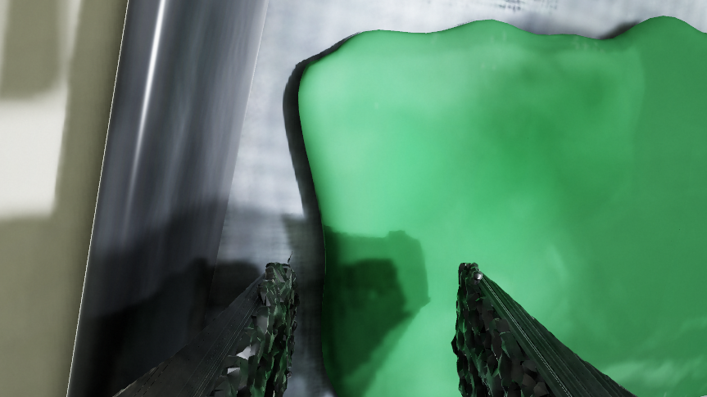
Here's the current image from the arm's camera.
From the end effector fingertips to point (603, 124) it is 7.0 cm.
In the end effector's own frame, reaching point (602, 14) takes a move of 5.7 cm to the right, 4.6 cm up and 4.8 cm forward.
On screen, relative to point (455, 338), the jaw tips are higher.
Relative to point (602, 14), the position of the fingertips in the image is lower.
